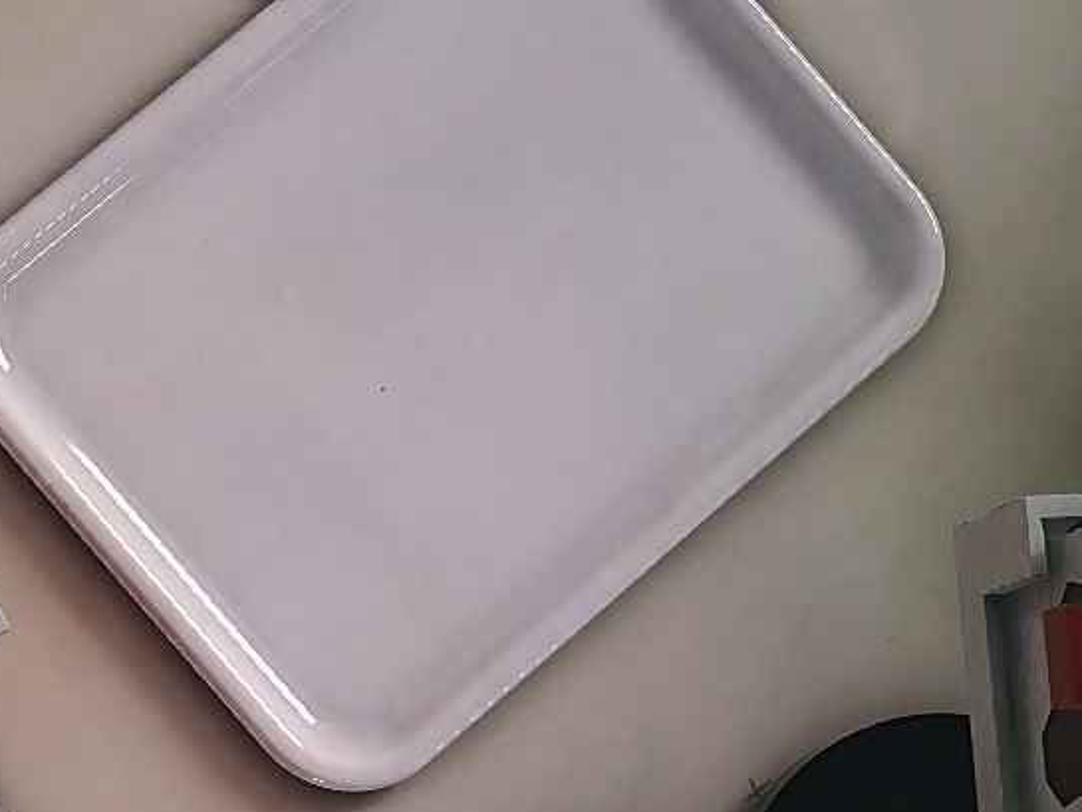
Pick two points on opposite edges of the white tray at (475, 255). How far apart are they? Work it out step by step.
Actual size ~ 26.1 cm
Opposite edges: (117, 578), (767, 14)
Size in the image = sqrt((767 - 117)**2 + (578 - 14)**2) = 861 px
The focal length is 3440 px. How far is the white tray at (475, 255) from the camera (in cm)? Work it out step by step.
Depth = focal length * actual size / size in the image = 3440 * 26.1 / 861 = 104.3 cm
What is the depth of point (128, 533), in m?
0.993
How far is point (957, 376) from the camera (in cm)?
103.4
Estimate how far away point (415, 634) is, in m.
1.004
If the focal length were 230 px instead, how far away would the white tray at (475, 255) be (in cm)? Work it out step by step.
Depth = focal length * actual size / size in the image = 230 * 26.1 / 861 = 7.0 cm
